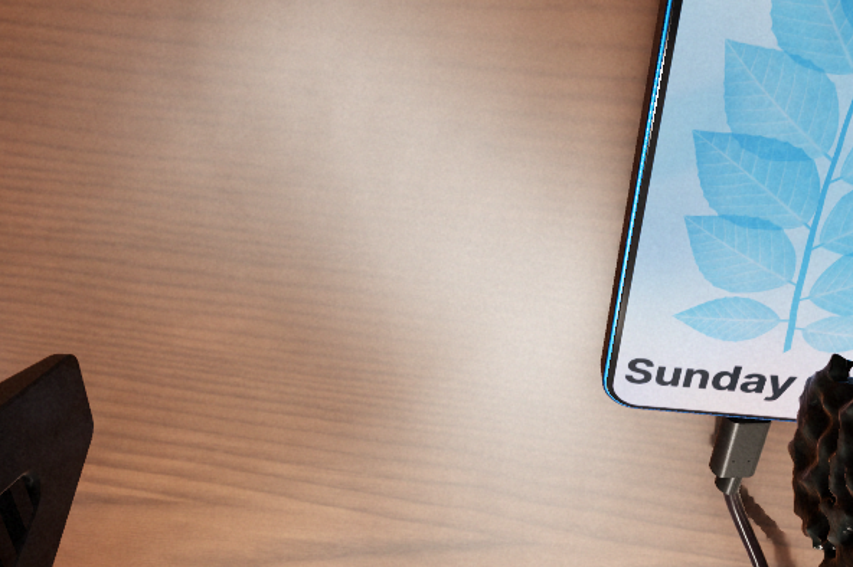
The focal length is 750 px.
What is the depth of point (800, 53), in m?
0.135
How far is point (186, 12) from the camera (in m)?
0.151
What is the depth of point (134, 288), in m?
0.193
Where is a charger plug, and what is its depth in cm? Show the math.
Location: (732, 466)
Edges: (714, 445), (759, 460)
Size in pixels = sqrt((759 - 714)**2 + (460 - 445)**2) = 47 px
Actual size ~ 1.2 cm
Distance = focal length * actual size / size in pixels = 750 * 1.2 / 47 = 19.1 cm
